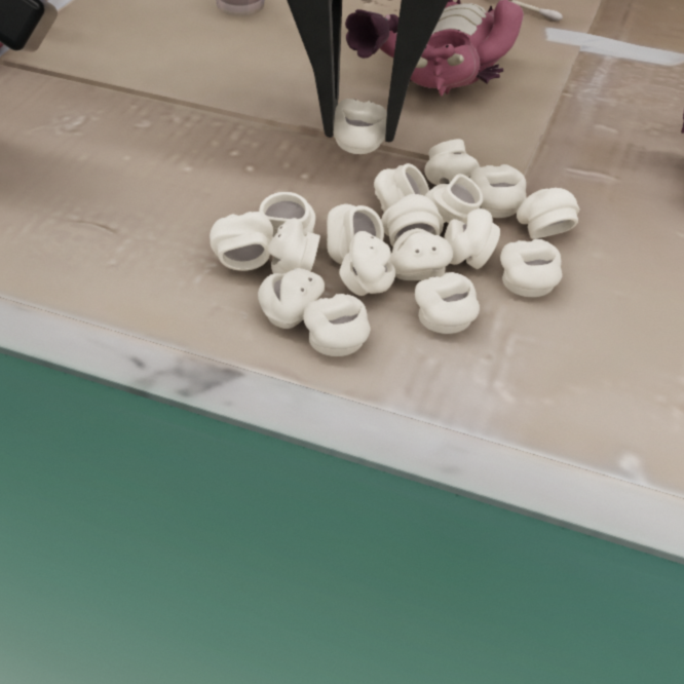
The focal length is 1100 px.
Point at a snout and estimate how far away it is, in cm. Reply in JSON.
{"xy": [353, 128], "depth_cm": 48.6}
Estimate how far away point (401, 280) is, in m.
0.459
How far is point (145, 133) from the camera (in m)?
0.539
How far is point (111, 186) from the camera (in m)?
0.506
